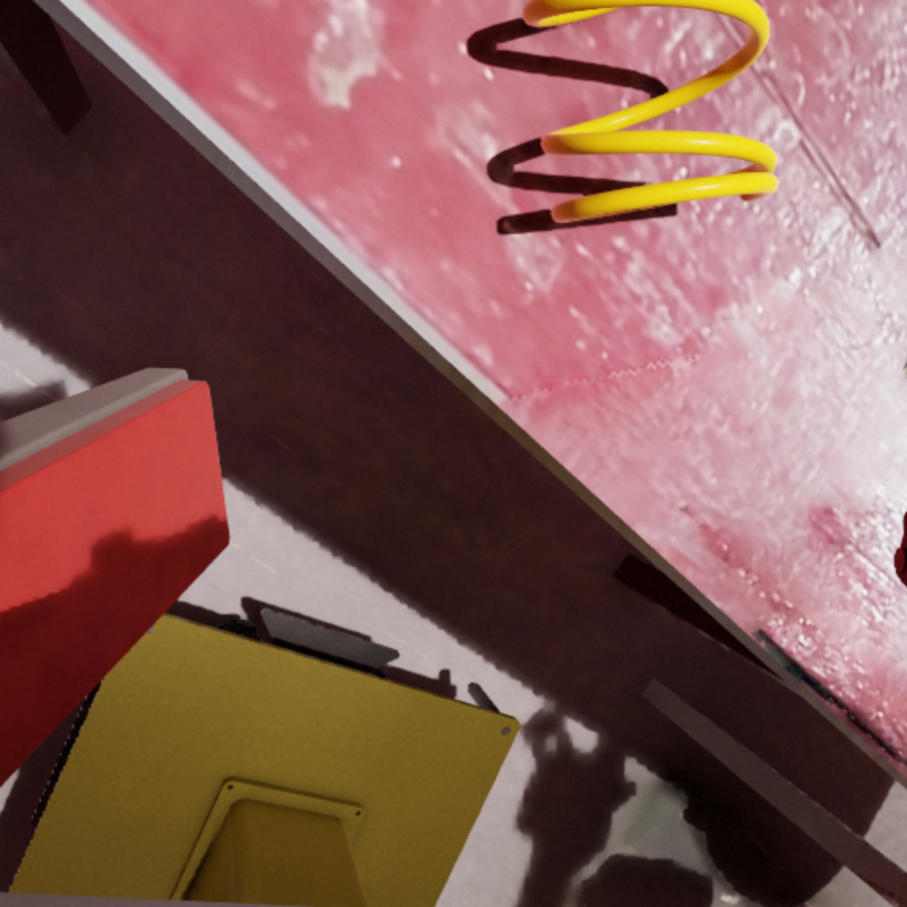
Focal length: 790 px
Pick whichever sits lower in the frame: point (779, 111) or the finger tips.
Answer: In the frame, the finger tips appear lower than point (779, 111).
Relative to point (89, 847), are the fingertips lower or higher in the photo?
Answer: The fingertips are higher in the photo.
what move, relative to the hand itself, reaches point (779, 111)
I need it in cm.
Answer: 5.9 centimeters to the right, 5.1 centimeters up and 14.4 centimeters forward to reach point (779, 111).
